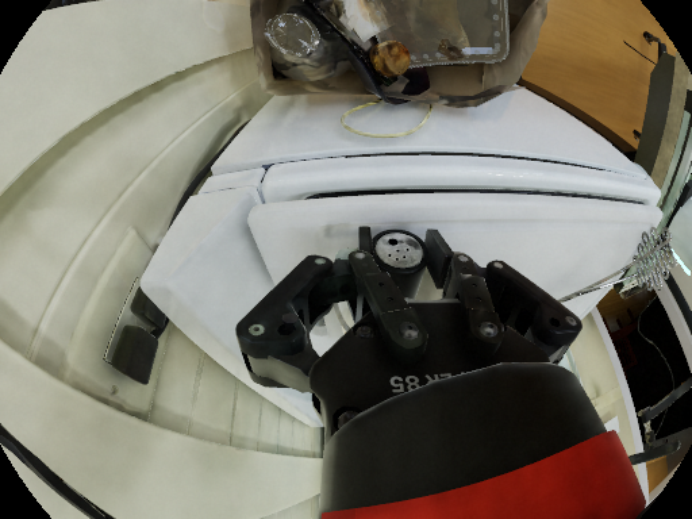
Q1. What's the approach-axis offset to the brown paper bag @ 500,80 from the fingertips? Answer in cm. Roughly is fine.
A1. 14 cm

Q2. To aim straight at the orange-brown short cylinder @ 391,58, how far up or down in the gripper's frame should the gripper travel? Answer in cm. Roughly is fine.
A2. 16 cm up

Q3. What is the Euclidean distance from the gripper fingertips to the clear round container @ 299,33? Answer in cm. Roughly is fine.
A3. 20 cm

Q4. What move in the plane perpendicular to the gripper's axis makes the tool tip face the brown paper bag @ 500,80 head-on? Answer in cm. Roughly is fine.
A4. 14 cm right; 14 cm up

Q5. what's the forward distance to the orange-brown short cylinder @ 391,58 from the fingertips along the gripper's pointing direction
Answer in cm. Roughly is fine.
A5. 19 cm

